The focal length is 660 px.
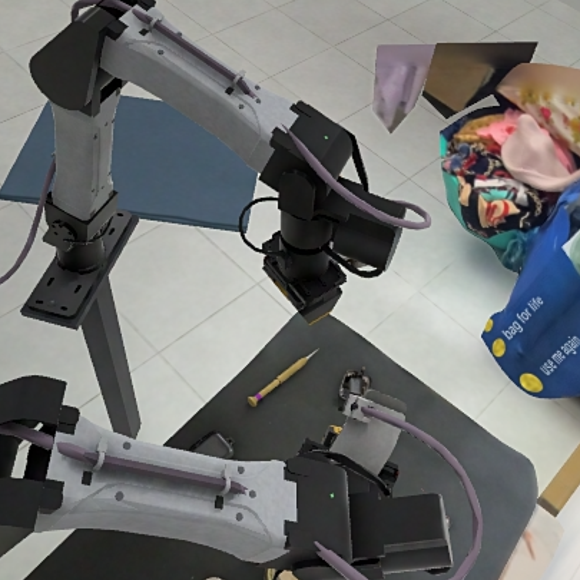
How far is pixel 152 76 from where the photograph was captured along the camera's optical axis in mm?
600

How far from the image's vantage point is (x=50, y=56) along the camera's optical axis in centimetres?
61.1

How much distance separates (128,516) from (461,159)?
1.546 metres

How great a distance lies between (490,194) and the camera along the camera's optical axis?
5.648 ft

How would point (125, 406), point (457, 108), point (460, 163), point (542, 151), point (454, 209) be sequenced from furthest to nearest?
point (457, 108) → point (454, 209) → point (460, 163) → point (542, 151) → point (125, 406)

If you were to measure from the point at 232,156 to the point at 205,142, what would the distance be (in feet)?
0.332

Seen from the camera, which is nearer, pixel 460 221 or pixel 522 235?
pixel 522 235

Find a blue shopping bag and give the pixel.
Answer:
(574, 317)

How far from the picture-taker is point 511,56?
7.900 ft

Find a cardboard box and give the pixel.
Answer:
(463, 65)

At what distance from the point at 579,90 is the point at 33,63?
1.258 meters

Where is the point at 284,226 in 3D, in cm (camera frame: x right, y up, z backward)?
(-0.6, 6.6, -68.6)

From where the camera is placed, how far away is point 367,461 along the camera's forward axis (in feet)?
2.108

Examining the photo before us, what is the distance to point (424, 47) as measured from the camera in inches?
94.06

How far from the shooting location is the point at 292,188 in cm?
61.2

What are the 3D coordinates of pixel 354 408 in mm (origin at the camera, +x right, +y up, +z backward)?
(61, -111, -628)

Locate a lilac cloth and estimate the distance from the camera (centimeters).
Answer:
(407, 66), 231.1 centimeters

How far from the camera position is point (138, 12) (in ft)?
1.926

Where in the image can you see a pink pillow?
(557,128)

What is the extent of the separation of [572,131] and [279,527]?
1336 mm

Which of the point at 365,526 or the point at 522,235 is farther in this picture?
the point at 522,235
